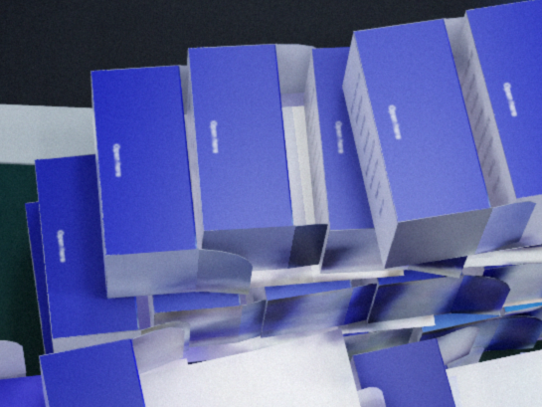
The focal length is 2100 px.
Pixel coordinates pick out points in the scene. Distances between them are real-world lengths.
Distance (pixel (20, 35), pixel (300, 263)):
0.3 m
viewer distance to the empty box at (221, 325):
1.4 m
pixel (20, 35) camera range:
1.6 m
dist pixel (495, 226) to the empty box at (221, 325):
0.2 m
